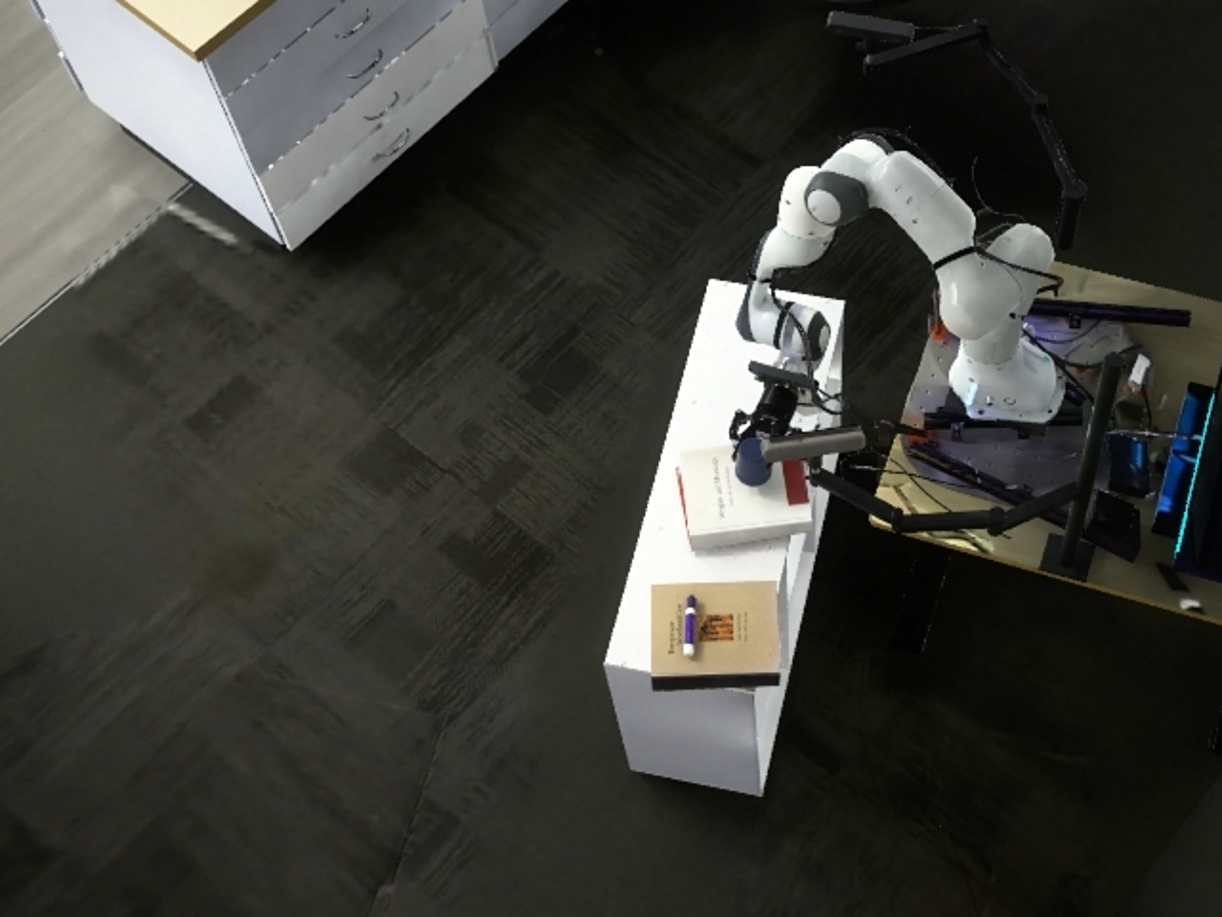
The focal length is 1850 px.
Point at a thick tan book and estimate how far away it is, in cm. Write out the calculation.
Position in the image: (716, 660)
Edge pixels: (651, 637), (779, 634)
Size in the image = sqrt((779 - 651)^2 + (637 - 634)^2) = 128 px
True size ≈ 24.3 cm
Depth = focal length * true size / size in the image = 1850 * 24.3 / 128 = 351.2 cm
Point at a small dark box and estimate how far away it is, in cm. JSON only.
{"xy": [1123, 463], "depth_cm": 351.1}
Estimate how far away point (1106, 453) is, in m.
3.556
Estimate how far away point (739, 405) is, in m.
3.814
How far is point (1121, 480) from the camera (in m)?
3.493
